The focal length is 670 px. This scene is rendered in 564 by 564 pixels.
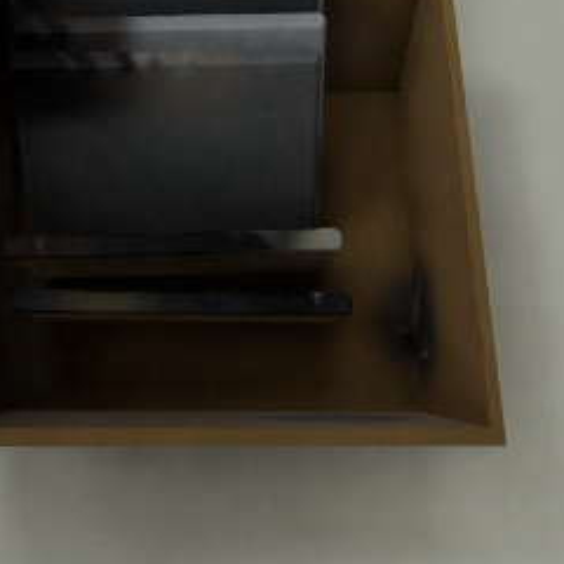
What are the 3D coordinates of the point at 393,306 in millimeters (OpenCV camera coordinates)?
(30, 6, 186)

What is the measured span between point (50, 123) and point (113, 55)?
23mm

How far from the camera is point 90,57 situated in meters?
0.150

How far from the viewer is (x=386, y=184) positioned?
18.9 cm

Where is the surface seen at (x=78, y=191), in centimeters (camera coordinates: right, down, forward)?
(-5.2, -2.3, 16.8)

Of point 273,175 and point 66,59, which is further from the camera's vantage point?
point 273,175

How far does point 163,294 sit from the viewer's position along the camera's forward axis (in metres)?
0.149

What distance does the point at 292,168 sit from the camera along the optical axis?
0.554ft

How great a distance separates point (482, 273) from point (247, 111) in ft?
0.214

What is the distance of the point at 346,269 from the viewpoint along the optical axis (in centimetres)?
18.6

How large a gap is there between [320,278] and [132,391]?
57 mm

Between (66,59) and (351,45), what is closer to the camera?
(66,59)

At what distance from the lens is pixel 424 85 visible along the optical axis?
16.8 centimetres

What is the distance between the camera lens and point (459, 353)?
15.2cm

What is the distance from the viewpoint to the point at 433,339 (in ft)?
0.557

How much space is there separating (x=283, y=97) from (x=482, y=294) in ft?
0.209

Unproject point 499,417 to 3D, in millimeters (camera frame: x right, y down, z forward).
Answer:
(41, 25, 138)

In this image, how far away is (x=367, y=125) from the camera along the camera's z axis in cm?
19.1

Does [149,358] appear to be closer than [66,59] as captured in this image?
No

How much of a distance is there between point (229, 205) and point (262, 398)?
0.164 ft

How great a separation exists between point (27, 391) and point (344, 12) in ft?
0.423
